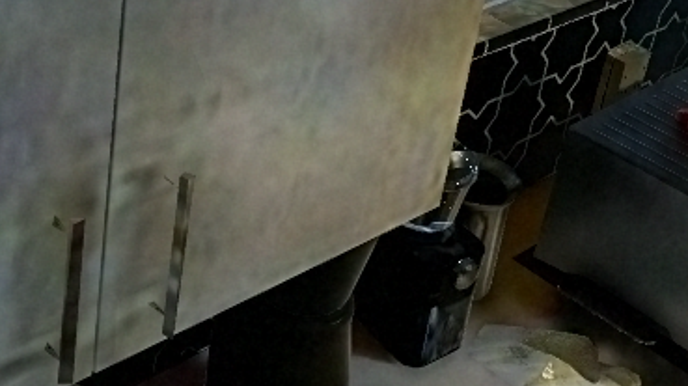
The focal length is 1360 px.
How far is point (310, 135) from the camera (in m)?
1.162
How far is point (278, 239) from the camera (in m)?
1.197
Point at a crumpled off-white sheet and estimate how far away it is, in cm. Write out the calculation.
Location: (537, 347)
Edge pixels: (468, 349), (639, 374)
Apparent span = sqrt((639 - 468)^2 + (374 - 349)^2) = 173 px
Physical span ≈ 22.9 cm
Depth = focal length * physical span / apparent span = 1360 * 22.9 / 173 = 180.0 cm
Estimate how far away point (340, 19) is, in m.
1.121
